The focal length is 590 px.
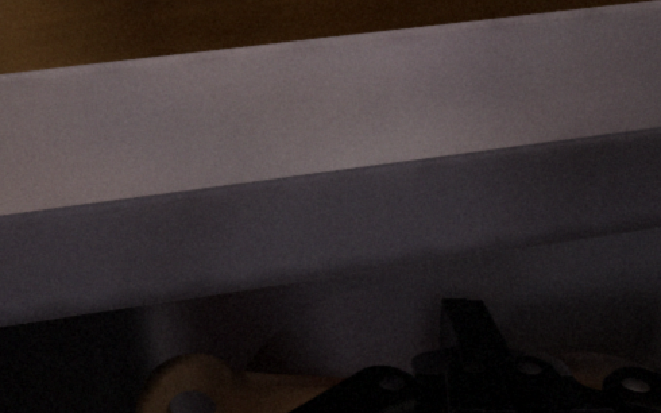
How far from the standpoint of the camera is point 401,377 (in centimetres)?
11.8

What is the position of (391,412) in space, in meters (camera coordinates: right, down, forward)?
(0.011, 0.038, 0.109)

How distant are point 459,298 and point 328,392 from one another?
0.06 m

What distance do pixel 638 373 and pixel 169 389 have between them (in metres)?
0.11

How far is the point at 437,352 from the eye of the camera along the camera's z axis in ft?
0.46

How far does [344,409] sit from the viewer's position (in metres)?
0.11

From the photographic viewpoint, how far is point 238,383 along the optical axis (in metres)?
0.15

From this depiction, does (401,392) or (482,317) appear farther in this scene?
(482,317)

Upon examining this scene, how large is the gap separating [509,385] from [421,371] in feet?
0.07

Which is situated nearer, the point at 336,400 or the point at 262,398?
the point at 336,400

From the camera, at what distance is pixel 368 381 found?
4.58 inches

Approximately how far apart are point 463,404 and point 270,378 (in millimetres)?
66

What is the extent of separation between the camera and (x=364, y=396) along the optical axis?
111mm

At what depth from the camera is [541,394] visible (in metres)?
0.11

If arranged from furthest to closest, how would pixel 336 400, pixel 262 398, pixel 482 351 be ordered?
pixel 262 398
pixel 482 351
pixel 336 400

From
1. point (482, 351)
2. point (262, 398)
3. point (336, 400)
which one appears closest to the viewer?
point (336, 400)

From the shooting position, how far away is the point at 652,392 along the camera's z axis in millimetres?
112

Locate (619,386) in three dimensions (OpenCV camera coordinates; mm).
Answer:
(56, 35, 114)

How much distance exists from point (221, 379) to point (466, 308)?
0.07 metres

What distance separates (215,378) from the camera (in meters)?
0.15

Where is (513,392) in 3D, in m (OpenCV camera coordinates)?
(0.036, 0.037, 0.116)

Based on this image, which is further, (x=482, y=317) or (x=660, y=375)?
(x=482, y=317)
